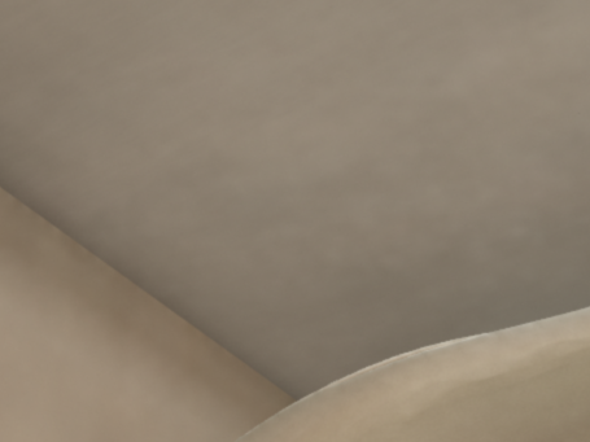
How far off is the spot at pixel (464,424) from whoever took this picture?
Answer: 738mm
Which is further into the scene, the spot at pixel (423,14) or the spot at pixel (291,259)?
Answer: the spot at pixel (291,259)
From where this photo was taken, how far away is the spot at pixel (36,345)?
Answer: 743mm
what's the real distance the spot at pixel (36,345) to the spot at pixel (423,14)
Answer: 449mm
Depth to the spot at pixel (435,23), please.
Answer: 644mm
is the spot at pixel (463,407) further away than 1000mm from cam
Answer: no
